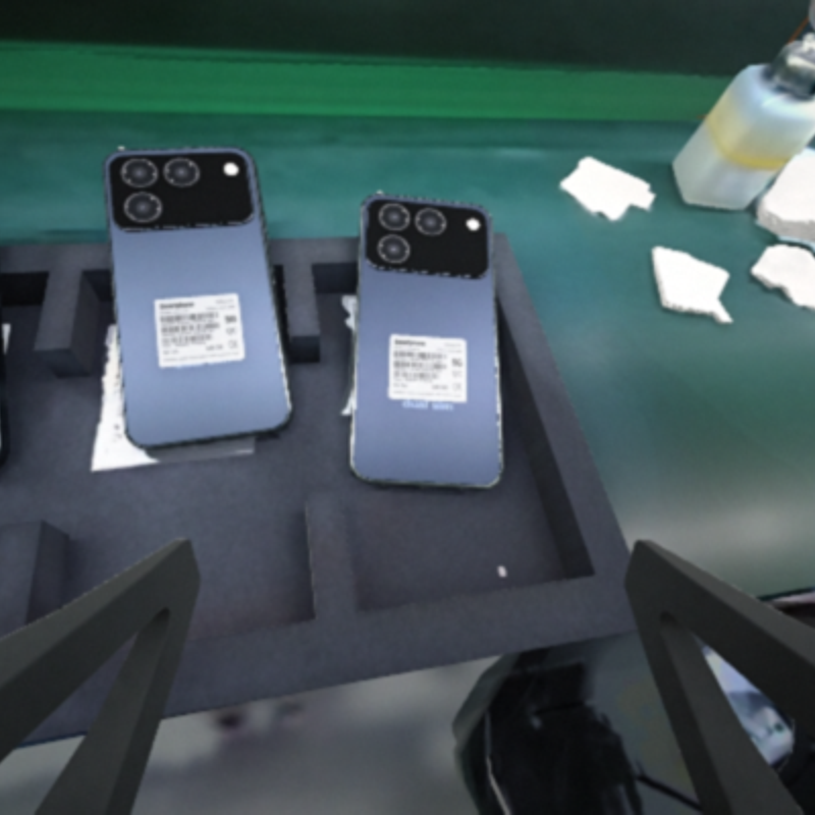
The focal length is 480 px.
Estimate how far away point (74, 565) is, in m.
0.202
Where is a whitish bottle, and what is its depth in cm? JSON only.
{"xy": [736, 155], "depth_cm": 34.5}
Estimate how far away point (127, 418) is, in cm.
22.4
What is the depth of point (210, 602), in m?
0.202
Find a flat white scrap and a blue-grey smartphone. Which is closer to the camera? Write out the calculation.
Flat white scrap: pixel (589, 178), depth ≈ 37.9 cm
Blue-grey smartphone: pixel (184, 345), depth ≈ 23.5 cm
Depths: 23.5 < 37.9
Closer: blue-grey smartphone
